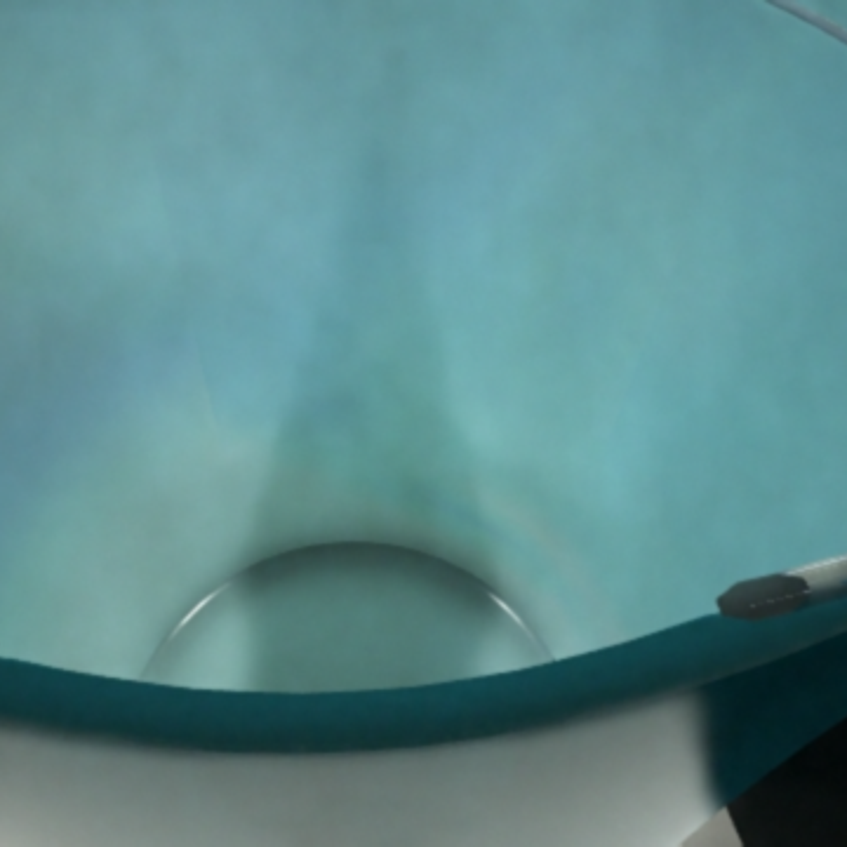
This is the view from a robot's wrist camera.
Query: How far would my fingertips travel in a straight line to get to the spot at pixel (x=325, y=269)?
Result: About 4.4 cm straight-line.
Query: How far does the spot at pixel (x=99, y=252) sit to either side of the jaws?
Result: 2.6 cm to the left.
Query: How far does the hand need to go straight ahead to be even with the spot at pixel (x=264, y=594)?
Result: Looks like 3.0 cm.
Query: Would moving the gripper 5 cm in its pointing direction leave it still before the spot at pixel (x=99, y=252)?
Result: no
Query: Sideways distance, fingertips to the spot at pixel (x=264, y=594)?
Result: 1.4 cm to the left, approximately.
